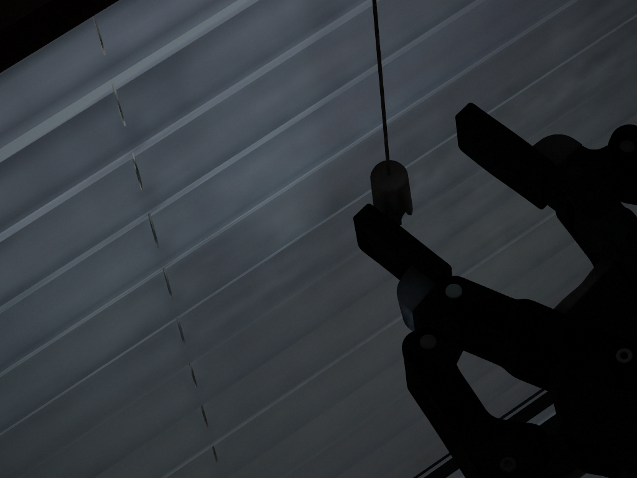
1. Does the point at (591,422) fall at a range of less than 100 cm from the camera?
Yes.
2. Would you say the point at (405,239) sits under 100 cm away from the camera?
Yes.
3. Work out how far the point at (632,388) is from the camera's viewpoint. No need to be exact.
66 cm.
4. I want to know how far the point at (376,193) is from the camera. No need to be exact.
71 cm.
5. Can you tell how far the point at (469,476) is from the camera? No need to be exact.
67 cm.
